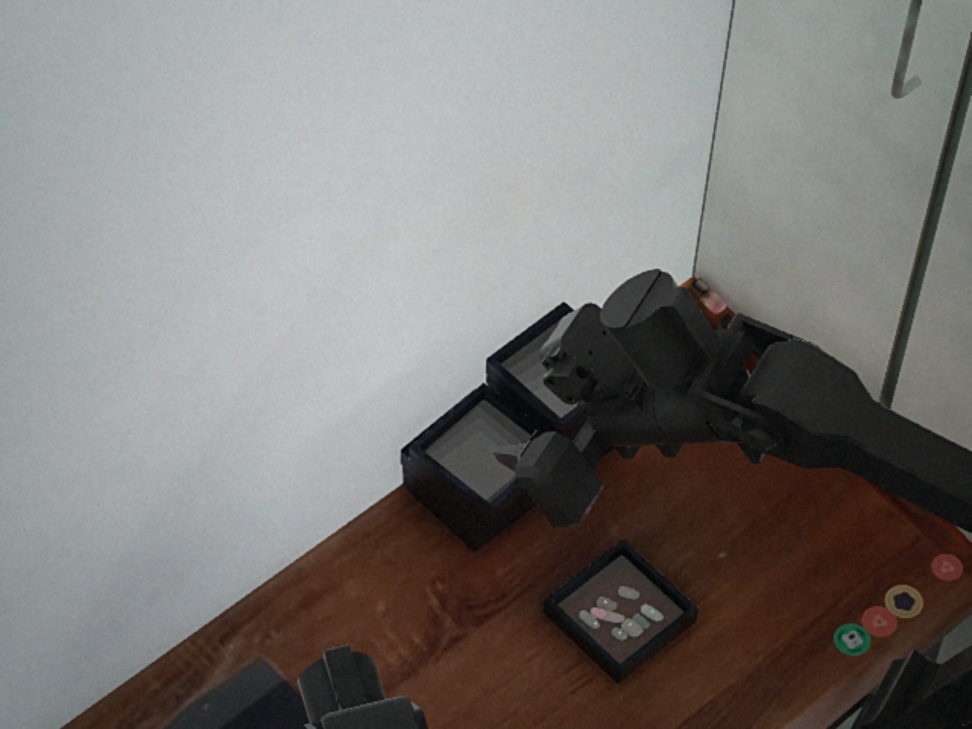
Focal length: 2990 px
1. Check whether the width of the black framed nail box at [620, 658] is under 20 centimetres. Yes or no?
yes
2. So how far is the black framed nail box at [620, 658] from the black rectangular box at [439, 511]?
approx. 20 centimetres
